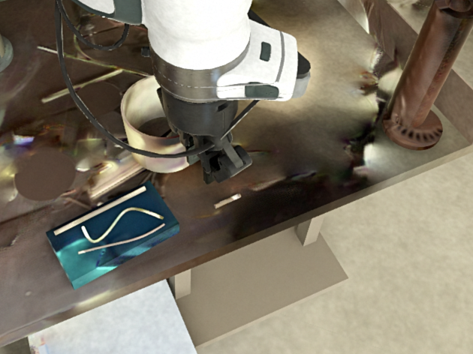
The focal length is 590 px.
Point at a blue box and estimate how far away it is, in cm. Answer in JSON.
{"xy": [101, 257], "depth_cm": 67.0}
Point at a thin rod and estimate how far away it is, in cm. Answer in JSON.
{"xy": [110, 205], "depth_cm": 70.9}
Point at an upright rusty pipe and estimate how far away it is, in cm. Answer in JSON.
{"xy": [423, 133], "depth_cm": 82.7}
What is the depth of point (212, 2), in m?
0.425
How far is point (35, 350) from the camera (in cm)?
115.3
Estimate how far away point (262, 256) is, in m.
1.359
